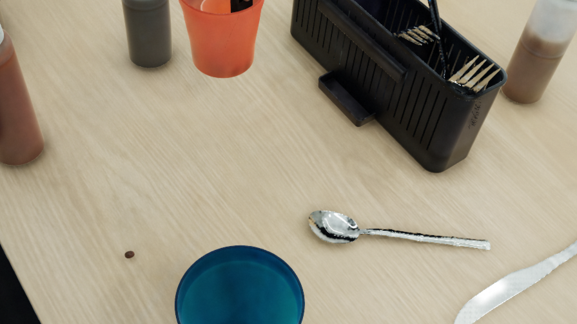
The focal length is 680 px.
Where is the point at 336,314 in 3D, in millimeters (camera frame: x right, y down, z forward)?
(41, 129, 578)

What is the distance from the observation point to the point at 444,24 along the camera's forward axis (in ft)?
2.142

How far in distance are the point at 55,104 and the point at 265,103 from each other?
0.715 ft

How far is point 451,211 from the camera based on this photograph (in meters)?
0.653

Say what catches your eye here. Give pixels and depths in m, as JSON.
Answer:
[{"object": "silver knife", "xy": [509, 287], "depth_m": 0.603}, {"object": "silver spoon", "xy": [326, 230], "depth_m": 0.626}, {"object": "utensil", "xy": [443, 58], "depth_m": 0.656}]

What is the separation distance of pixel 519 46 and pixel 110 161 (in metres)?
0.434

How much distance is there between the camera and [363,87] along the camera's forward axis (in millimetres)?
708

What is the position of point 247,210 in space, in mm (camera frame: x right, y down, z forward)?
(-39, 46, 637)

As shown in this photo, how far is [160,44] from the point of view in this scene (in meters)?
0.718

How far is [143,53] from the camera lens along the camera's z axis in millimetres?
722

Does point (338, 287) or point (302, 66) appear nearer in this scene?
point (338, 287)

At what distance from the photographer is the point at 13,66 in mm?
568

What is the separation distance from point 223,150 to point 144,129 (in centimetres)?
8.5

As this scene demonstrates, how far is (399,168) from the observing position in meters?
0.681

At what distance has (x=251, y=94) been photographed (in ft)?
2.394

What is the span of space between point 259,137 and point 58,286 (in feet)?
0.793

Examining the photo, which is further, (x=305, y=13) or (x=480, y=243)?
(x=305, y=13)

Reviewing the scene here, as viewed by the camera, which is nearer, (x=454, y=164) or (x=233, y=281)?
(x=233, y=281)
